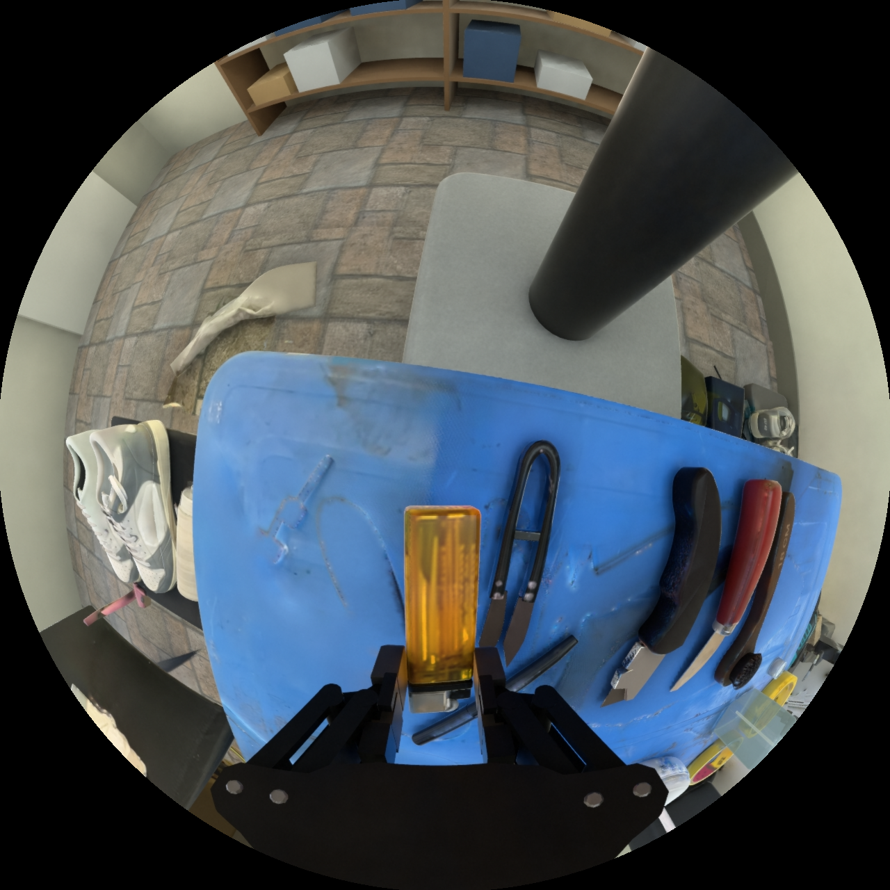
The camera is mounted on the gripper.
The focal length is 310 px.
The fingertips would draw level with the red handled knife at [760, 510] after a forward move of 26 millimeters.
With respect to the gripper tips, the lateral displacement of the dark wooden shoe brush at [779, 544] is 259 millimeters right.
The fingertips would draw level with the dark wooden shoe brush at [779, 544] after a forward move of 33 millimeters.
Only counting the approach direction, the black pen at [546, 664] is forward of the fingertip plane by 39 millimeters.
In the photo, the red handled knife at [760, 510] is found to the right of the gripper.
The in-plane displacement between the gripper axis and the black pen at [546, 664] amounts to 57 millimeters right and 43 millimeters down.
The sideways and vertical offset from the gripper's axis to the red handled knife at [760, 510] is 200 millimeters right and 36 millimeters up.
